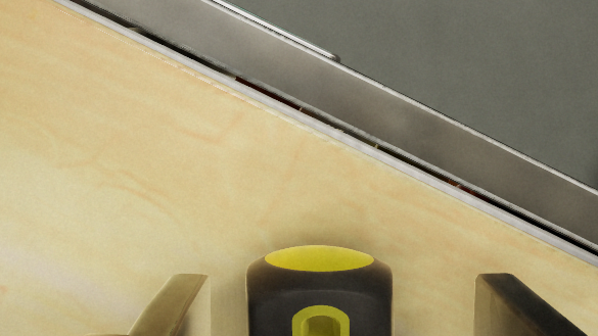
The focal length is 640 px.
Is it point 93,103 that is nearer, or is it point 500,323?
point 500,323

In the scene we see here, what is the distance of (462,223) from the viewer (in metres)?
0.143

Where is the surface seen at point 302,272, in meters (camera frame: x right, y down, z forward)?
(0.001, 0.019, 0.117)

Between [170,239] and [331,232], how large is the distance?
36mm

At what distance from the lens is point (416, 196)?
0.143m

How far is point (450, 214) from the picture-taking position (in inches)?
5.63

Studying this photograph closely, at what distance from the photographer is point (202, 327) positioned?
0.113m

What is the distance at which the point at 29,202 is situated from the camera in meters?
0.142

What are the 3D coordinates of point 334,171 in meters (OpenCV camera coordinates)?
(0.008, 0.001, 0.142)

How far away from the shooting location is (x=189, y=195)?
0.142m

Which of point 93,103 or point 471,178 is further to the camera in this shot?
point 471,178

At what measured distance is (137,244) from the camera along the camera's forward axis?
0.143 m

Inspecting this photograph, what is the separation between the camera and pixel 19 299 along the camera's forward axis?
0.144 m

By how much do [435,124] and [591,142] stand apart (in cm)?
26.8

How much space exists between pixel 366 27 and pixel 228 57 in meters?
0.233

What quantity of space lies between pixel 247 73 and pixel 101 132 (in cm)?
6.8

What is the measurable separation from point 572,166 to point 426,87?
0.112m

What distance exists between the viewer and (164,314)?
0.096 metres

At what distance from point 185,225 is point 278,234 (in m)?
0.021

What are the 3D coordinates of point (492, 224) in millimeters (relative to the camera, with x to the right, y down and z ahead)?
(44, 13, 143)

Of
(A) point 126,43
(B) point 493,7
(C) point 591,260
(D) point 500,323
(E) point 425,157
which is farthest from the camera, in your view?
(B) point 493,7

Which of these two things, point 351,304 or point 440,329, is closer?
point 351,304

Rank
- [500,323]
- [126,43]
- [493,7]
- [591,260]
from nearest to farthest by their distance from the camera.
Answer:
[500,323] < [126,43] < [591,260] < [493,7]
